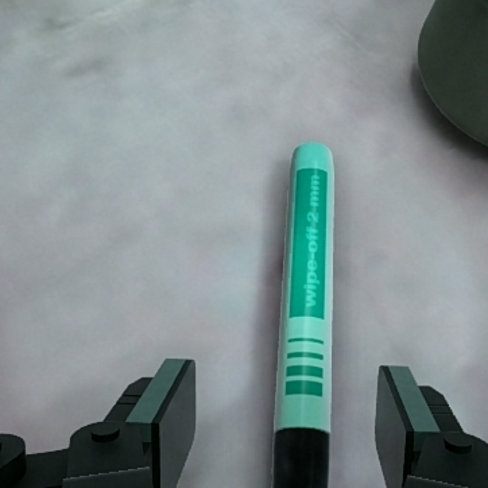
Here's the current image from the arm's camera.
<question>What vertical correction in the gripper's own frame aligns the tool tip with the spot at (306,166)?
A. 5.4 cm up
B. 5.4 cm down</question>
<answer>A.</answer>
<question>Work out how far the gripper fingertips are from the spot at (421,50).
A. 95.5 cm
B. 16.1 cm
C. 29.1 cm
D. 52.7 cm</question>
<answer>B.</answer>
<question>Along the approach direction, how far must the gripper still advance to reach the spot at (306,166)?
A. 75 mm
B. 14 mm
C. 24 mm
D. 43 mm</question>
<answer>A.</answer>
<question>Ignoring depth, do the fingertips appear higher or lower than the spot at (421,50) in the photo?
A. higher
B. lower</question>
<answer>B.</answer>
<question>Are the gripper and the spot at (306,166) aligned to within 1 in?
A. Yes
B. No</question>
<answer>B.</answer>
